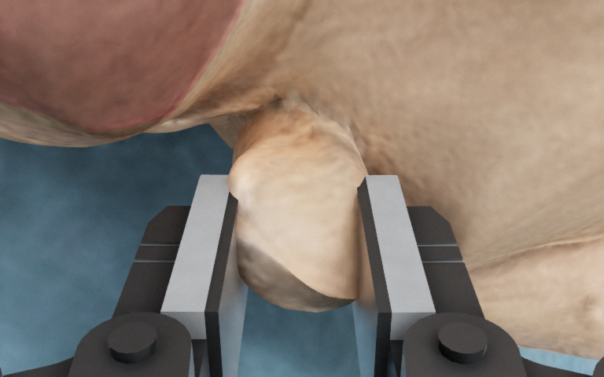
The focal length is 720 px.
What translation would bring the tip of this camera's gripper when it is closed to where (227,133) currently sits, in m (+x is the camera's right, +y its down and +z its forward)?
(-0.016, -0.021, 0.044)

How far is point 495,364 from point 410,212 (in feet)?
0.129

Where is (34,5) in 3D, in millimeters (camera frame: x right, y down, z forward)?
(-29, -20, 78)

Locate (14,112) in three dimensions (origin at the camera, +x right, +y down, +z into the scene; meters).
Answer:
(-0.038, -0.010, 0.094)

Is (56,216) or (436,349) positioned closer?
(436,349)

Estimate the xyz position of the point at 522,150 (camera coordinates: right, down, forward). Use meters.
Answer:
(0.034, -0.006, 0.110)

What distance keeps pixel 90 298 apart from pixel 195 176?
0.045 m

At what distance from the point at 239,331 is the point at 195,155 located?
9.8cm

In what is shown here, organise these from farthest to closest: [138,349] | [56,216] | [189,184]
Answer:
[189,184]
[56,216]
[138,349]

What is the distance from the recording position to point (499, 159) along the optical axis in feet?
0.366

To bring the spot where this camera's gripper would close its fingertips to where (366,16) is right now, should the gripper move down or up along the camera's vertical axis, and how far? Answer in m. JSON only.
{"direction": "up", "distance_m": 0.036}

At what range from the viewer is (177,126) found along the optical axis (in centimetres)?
14.2

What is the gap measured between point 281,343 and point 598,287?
8.5 centimetres

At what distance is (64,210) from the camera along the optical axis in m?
0.171

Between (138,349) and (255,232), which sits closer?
(138,349)

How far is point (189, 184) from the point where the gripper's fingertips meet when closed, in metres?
0.086

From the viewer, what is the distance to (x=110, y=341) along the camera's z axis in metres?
0.074

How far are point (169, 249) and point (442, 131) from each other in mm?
46

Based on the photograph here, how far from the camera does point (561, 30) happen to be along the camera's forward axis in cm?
9.9

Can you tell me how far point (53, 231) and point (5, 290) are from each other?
18mm

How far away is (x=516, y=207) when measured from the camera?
0.116 metres

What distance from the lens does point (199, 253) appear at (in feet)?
0.304

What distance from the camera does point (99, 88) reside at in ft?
0.292

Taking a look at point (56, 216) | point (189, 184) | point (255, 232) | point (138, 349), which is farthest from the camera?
point (189, 184)

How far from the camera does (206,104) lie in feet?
0.424

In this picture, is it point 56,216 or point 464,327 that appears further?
point 56,216

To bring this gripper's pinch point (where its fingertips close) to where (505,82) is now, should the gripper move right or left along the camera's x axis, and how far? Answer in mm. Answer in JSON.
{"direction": "right", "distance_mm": 30}
